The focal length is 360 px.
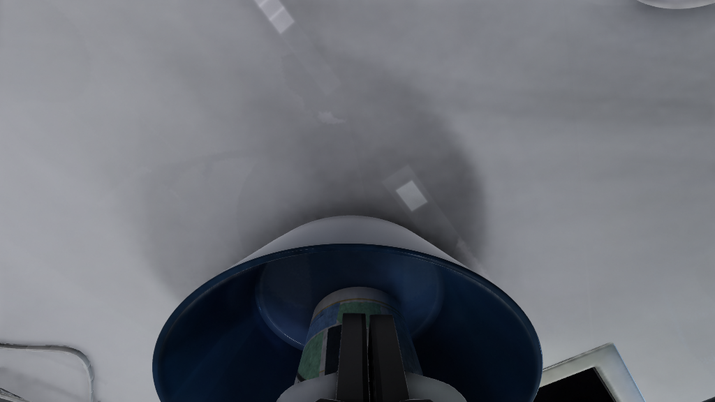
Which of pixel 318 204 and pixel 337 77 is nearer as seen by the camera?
pixel 337 77

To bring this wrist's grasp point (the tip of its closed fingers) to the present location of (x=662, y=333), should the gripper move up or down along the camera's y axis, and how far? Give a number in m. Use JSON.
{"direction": "down", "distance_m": 0.050}

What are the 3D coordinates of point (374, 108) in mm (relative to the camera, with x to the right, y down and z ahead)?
(8, -43, 167)

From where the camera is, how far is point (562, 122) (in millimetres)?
172

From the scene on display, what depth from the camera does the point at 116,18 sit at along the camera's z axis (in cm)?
14.6

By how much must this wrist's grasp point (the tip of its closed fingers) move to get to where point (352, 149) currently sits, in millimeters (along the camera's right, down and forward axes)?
(-5, -69, 69)

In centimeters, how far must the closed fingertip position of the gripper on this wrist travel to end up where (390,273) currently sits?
10.7

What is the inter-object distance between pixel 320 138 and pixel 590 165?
13.9 centimetres

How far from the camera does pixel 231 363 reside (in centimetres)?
20.4

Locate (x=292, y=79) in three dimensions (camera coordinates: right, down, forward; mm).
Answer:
(-29, -54, 160)

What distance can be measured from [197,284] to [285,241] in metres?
0.109

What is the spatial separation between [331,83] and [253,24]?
0.039m

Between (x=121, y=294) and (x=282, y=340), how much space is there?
0.342 feet

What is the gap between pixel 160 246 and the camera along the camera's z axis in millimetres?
204

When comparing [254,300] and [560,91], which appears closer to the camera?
[560,91]

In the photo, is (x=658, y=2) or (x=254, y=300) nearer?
(x=658, y=2)

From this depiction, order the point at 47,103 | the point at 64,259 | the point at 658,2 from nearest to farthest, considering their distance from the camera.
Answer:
the point at 658,2, the point at 47,103, the point at 64,259

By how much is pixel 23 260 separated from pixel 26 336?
0.230 ft

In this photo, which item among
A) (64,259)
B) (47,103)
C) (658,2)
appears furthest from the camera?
(64,259)

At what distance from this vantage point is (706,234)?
207 mm

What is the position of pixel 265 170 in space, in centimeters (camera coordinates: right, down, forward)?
(-4.7, -1.5, 18.2)

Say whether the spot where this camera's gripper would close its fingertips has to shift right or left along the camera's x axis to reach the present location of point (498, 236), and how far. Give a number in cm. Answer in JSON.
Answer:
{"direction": "right", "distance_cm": 7.8}

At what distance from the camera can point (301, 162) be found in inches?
7.08

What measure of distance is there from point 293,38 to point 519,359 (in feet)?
0.584

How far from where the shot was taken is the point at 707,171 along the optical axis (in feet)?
0.612

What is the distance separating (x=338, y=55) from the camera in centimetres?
15.5

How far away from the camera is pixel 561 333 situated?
0.815 feet
